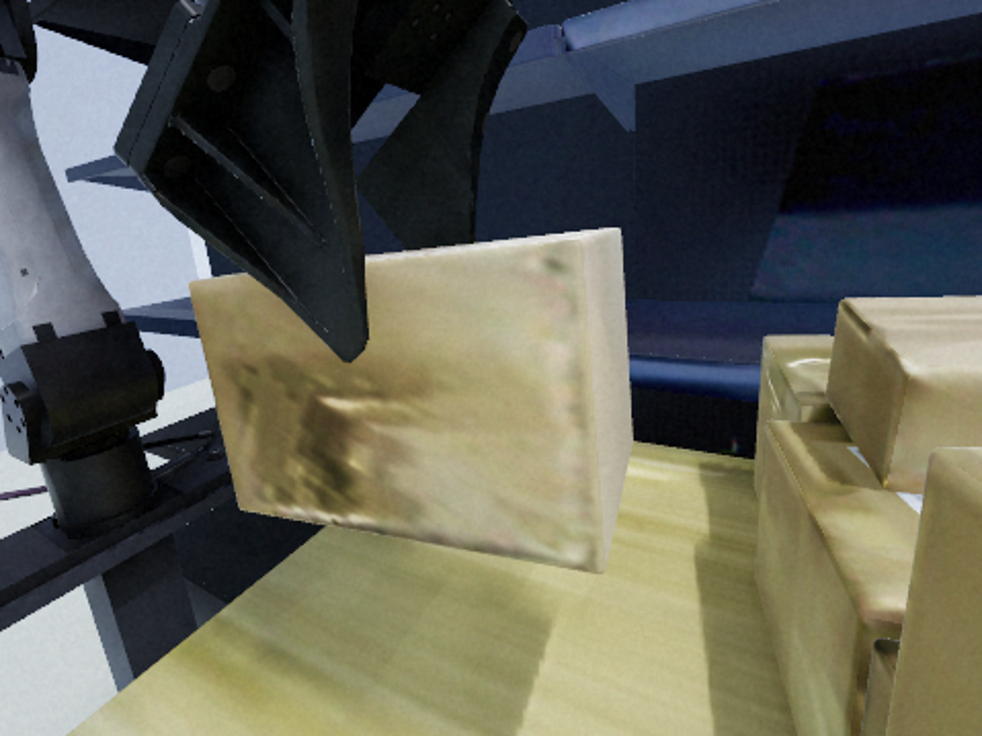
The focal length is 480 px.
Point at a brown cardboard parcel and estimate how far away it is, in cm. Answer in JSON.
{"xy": [534, 355], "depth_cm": 12.4}
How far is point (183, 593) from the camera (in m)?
0.412
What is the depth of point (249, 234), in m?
0.148
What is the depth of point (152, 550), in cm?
38.9
